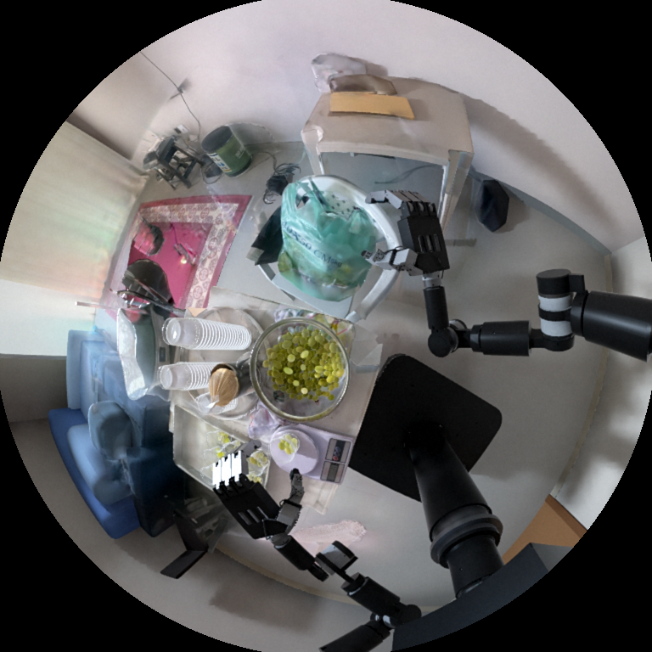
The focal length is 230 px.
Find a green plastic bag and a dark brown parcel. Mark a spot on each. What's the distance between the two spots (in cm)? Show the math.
Green plastic bag: at (315, 243), depth ≈ 66.4 cm
Dark brown parcel: at (350, 85), depth ≈ 63.9 cm
Difference across the image ≈ 88.7 cm
Depth difference = 66.4 - 63.9 = 2.5 cm
Straight-line distance = √(difference across the image² + depth difference²) = √(88.7² + 2.5²) = 88.7 cm
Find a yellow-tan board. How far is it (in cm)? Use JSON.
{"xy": [344, 107], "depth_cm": 66.6}
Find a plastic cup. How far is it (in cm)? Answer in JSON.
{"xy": [166, 377], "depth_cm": 44.1}
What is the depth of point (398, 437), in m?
0.856
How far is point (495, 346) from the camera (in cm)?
36.5
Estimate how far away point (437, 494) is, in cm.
40.3
